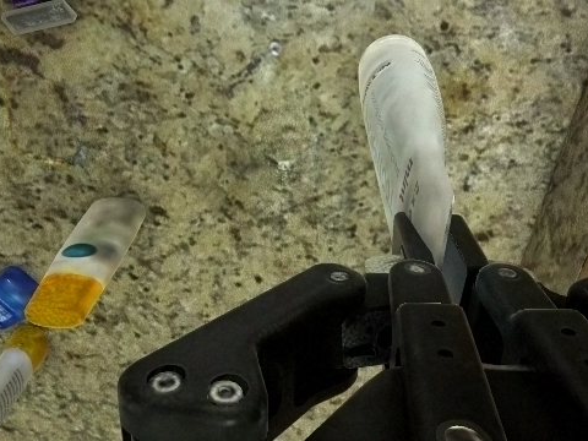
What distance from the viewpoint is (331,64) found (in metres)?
0.355

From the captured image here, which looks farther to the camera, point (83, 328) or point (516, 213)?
point (83, 328)

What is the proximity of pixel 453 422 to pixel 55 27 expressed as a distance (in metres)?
0.359

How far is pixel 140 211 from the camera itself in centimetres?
41.0

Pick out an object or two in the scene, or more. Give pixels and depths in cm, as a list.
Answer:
- white tube (4, 398): 43.4 cm
- blue small container (3, 301): 45.3 cm
- white bottle (105, 217): 39.2 cm

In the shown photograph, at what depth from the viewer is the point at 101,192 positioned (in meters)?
0.416

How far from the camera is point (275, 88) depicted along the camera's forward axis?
14.42 inches

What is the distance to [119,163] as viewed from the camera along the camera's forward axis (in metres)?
0.402

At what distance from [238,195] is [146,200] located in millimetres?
68

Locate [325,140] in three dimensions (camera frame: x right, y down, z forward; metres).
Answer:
(0.021, -0.054, 0.382)

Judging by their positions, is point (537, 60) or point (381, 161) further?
point (537, 60)

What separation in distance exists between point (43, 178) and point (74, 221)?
0.039m

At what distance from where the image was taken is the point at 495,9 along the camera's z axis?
0.332 m

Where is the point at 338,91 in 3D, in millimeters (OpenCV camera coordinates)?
(29, -83, 364)

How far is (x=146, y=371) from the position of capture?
0.300ft

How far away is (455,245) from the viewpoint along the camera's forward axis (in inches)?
5.82

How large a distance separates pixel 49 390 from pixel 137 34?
1.141 ft

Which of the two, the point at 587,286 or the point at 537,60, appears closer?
the point at 587,286
